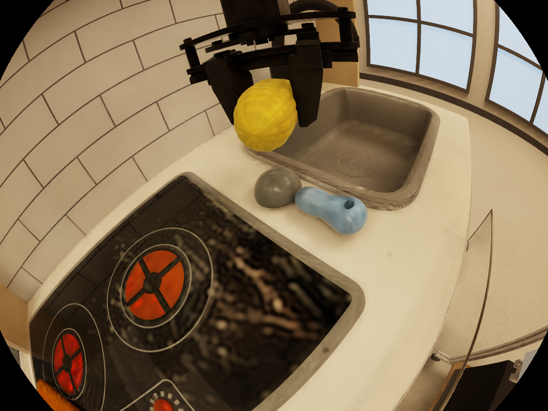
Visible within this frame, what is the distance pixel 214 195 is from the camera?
15.6 centimetres

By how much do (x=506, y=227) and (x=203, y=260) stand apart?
150.9 centimetres

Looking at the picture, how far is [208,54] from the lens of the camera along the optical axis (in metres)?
0.18

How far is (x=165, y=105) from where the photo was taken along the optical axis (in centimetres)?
17.9

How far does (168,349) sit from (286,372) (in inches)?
2.42

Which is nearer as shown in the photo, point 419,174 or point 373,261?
point 373,261

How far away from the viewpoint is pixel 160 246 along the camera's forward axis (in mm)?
129

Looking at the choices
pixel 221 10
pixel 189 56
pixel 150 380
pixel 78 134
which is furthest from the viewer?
pixel 221 10

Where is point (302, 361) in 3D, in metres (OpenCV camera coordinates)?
(0.012, 0.068, 0.072)

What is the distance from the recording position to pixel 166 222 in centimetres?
14.5

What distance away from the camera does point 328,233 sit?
121 millimetres

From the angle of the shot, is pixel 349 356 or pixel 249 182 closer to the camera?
pixel 349 356

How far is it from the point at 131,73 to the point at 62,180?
0.12 meters

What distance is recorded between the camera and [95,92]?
11.8cm

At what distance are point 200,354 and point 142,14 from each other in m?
0.27

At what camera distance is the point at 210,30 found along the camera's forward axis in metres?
0.17

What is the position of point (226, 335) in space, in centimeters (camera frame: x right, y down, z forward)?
(-2.3, 6.3, 8.5)
